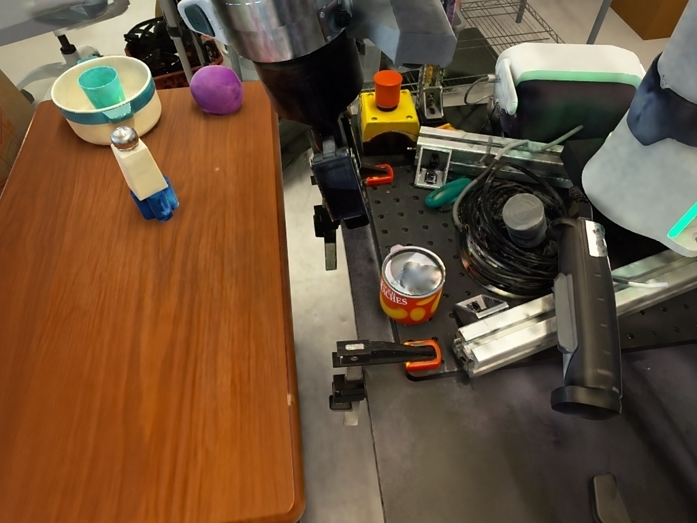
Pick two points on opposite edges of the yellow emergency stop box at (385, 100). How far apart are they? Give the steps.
Real span ~ 11.3 cm
Edges: (383, 70), (391, 154)
Span in pixels = sqrt((391 - 383)**2 + (154 - 70)**2) = 84 px
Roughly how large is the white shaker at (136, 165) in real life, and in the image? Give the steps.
Real span ~ 8.1 cm
Edges: (116, 128), (153, 194)
Span in pixels = sqrt((153 - 116)**2 + (194 - 128)**2) = 76 px
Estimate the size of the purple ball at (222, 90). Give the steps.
Real span ~ 7.1 cm
Edges: (190, 90), (243, 90)
Span in pixels = 243 - 190 = 53 px
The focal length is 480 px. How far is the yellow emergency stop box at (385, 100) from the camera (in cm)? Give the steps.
Distance from the camera = focal length * real span / span in pixels = 480 * 11.3 / 84 = 64.6 cm
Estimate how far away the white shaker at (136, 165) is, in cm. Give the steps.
Distance from the camera = focal length * real span / span in pixels = 480 * 8.1 / 76 = 51.2 cm
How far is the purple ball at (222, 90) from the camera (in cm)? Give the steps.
Distance from the camera = focal length * real span / span in pixels = 480 * 7.1 / 53 = 64.3 cm
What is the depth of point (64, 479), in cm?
39.4
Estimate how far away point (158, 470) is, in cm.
39.7
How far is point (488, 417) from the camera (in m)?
0.47
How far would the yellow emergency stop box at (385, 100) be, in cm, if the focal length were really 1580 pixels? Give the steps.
Distance from the camera = focal length * real span / span in pixels = 1580 * 11.3 / 84 = 212.5 cm
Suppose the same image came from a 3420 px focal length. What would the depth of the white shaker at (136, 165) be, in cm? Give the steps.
Distance from the camera = focal length * real span / span in pixels = 3420 * 8.1 / 76 = 364.5 cm
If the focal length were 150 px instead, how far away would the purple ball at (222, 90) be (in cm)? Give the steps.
Distance from the camera = focal length * real span / span in pixels = 150 * 7.1 / 53 = 20.1 cm
